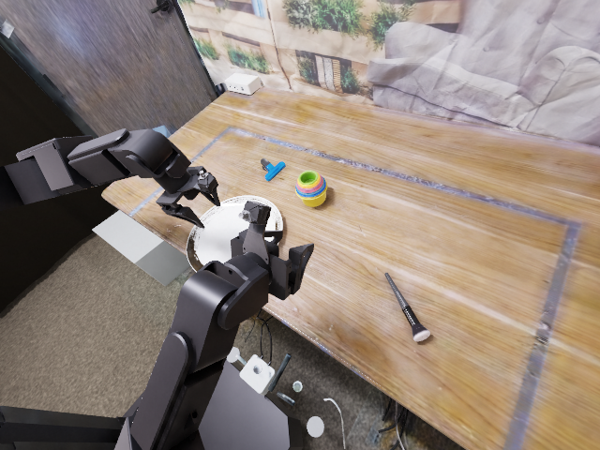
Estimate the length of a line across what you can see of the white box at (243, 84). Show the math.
Actual size ≈ 15.5 cm
Edge pixels: (225, 81), (260, 87)
Size in the image = √((260 − 225)² + (87 − 81)²) = 36 px
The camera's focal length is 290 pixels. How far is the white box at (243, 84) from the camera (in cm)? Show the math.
Depth = focal length × actual size / size in the image = 290 × 15.5 / 36 = 124.9 cm
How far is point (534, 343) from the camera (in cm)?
49.9
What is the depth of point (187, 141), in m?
1.116
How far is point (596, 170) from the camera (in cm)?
66.8
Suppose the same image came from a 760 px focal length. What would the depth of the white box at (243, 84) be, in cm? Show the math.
Depth = focal length × actual size / size in the image = 760 × 15.5 / 36 = 327.2 cm
